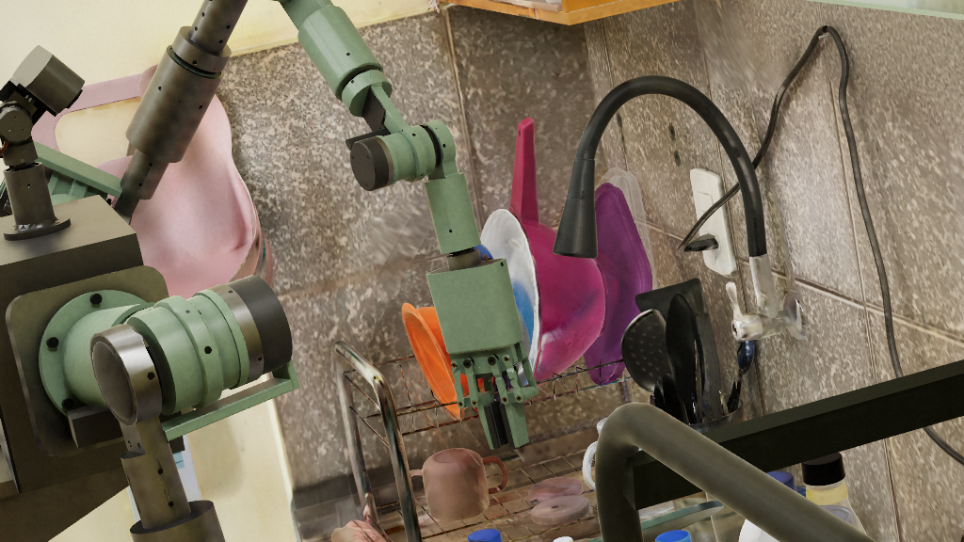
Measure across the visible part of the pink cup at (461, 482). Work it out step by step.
True size: about 10.9 cm
Edges: (424, 490), (507, 474)
Size in the image = sqrt((507 - 424)^2 + (490 - 474)^2) = 85 px
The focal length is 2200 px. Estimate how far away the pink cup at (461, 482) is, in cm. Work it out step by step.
Depth = focal length * true size / size in the image = 2200 * 10.9 / 85 = 282.1 cm
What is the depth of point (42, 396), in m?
2.014
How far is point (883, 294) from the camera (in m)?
2.170
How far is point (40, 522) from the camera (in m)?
2.209
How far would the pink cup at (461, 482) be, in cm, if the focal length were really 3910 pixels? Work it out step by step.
Depth = focal length * true size / size in the image = 3910 * 10.9 / 85 = 501.4 cm
